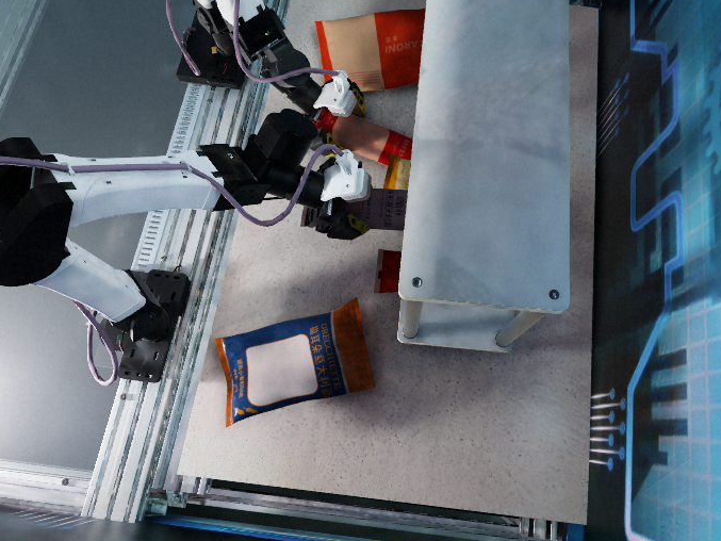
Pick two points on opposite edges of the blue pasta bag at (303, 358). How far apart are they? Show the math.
Real size ~ 24.5 cm
Edge pixels: (225, 380), (365, 342)
Apparent size = sqrt((365 - 225)**2 + (380 - 342)**2) = 145 px
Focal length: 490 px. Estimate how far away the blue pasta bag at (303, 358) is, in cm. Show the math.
Distance = focal length * real size / apparent size = 490 * 24.5 / 145 = 82.8 cm
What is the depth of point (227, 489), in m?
0.868
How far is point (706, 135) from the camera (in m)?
0.631
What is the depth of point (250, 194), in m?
0.665
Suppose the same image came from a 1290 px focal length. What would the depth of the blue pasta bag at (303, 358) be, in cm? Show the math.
Distance = focal length * real size / apparent size = 1290 * 24.5 / 145 = 218.0 cm
